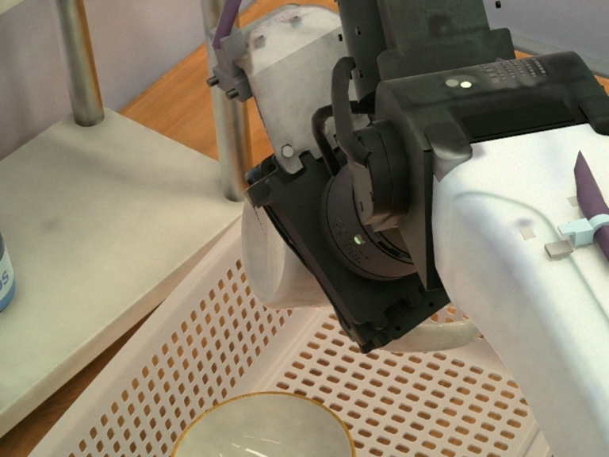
Prompt: If you stretched a string from pixel (158, 210) straight to pixel (68, 232), how long would it be?
Response: about 2.7 in

Prompt: If you stretched a string from the white plastic bin seen at (188, 289) straight to pixel (72, 174), how long would it be?
Response: about 8.3 in

Prompt: If you stretched a string from pixel (515, 119) straight to pixel (361, 61), how long would it be?
Response: about 4.6 in

Prompt: If you stretched a string from pixel (511, 369) straight to pixel (597, 448), how long would it be?
Response: about 2.7 in

